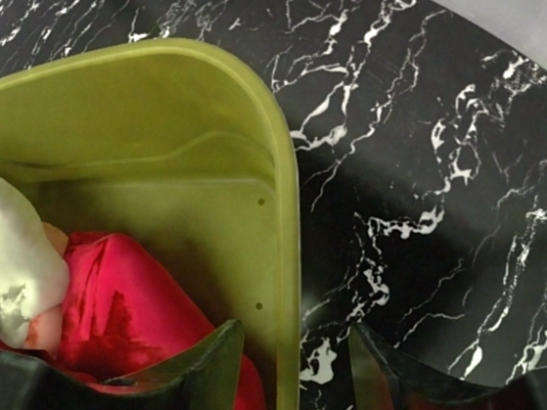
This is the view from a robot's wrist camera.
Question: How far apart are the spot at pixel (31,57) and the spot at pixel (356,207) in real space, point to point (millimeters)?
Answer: 461

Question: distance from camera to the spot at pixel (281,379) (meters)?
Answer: 0.126

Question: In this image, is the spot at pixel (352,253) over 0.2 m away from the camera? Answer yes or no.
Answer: yes

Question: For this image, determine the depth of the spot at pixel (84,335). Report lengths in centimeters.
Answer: 21.6

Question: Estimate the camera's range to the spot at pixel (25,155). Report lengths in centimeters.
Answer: 28.9

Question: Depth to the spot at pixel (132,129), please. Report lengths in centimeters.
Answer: 24.6

